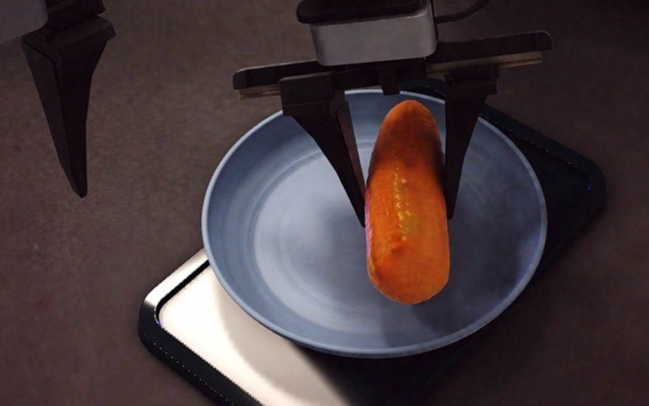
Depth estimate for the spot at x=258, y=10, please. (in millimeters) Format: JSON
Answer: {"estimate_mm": 857}
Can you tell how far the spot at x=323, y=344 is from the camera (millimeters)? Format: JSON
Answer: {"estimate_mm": 619}
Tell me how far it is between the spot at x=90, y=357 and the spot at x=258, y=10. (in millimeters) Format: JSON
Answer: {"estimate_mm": 308}
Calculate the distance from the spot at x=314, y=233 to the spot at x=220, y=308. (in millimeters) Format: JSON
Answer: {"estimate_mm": 72}
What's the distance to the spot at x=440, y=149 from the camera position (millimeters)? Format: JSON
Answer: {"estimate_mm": 681}
